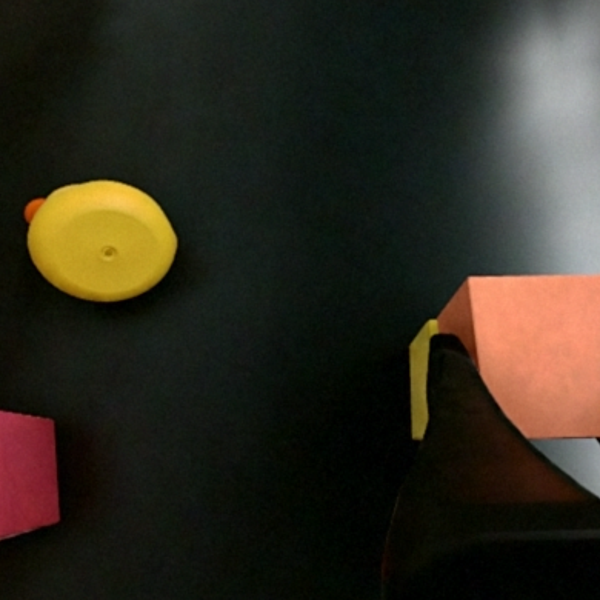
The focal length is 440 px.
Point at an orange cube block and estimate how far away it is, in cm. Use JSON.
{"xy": [533, 373], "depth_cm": 9.3}
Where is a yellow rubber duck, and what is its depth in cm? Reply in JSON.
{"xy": [136, 242], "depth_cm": 16.3}
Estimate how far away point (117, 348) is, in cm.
17.3
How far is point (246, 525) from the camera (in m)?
0.151
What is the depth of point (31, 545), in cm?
14.8
